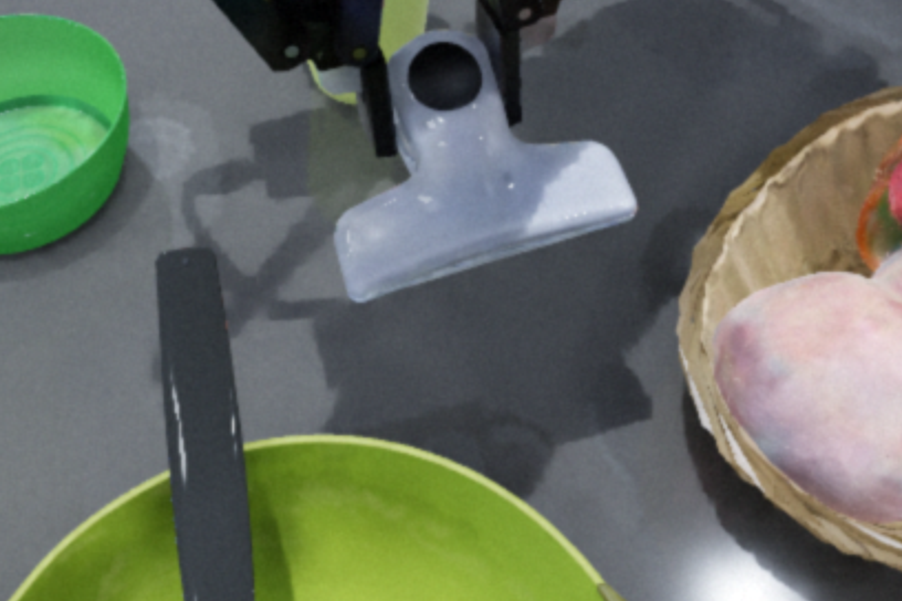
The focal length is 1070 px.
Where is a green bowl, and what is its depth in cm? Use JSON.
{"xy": [25, 100], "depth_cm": 52.7}
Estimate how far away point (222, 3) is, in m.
0.271
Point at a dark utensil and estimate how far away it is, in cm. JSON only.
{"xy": [200, 332], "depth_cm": 31.5}
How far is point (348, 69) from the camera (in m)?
0.303
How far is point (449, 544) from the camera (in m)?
0.334
